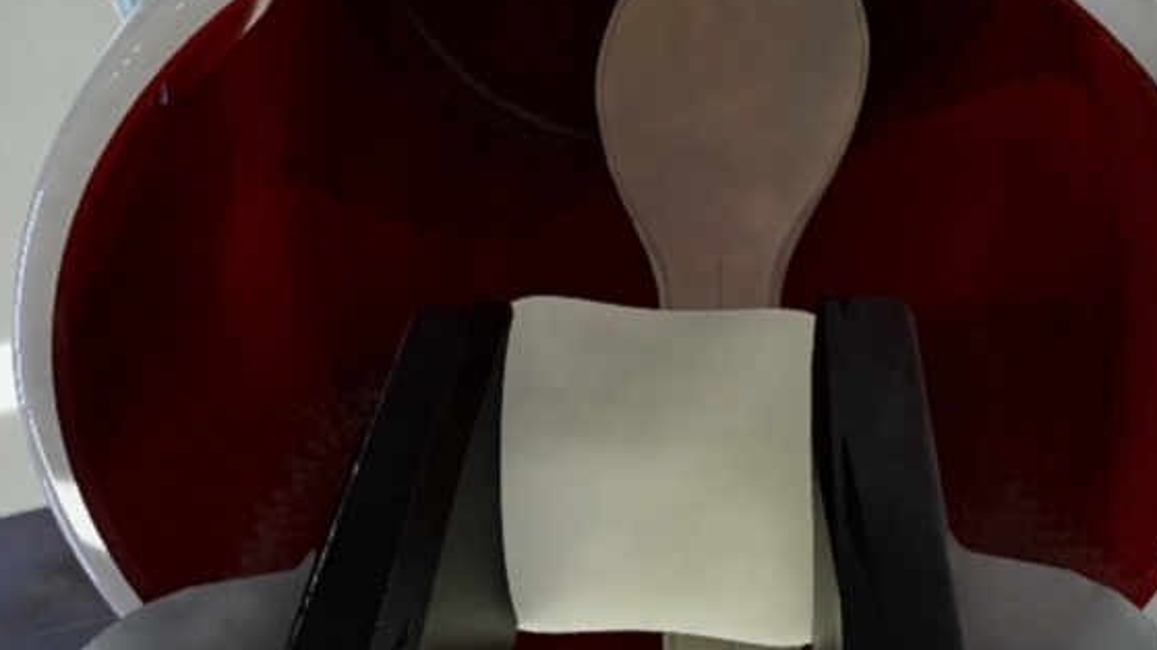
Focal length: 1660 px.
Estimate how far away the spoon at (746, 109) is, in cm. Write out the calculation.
Actual size: about 3.0 cm
Endpoints: (598, 109), (858, 109)
Apparent size = 858 - 598 = 260 px
Depth = focal length * actual size / apparent size = 1660 * 3.0 / 260 = 19.2 cm
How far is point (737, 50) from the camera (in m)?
0.203
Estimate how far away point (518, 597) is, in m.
0.114
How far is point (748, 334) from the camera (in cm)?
11.8
